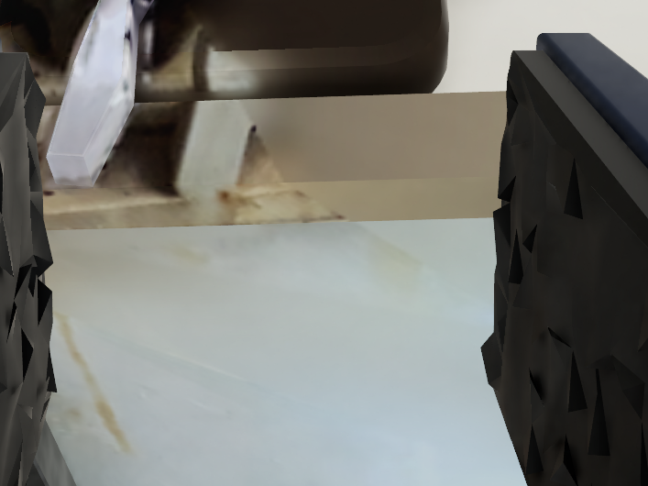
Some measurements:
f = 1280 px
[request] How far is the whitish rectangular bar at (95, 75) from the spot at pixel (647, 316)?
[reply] About 493 mm.
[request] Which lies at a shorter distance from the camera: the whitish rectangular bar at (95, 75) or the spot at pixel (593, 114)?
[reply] The spot at pixel (593, 114).
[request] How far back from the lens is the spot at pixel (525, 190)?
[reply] About 80 mm.
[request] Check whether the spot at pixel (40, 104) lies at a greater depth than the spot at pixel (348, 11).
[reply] Nope.
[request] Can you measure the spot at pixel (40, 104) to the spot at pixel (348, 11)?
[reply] About 501 mm.
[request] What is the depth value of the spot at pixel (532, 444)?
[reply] About 79 mm.
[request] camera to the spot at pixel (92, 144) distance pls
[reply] About 510 mm.
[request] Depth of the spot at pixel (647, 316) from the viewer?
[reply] About 54 mm.
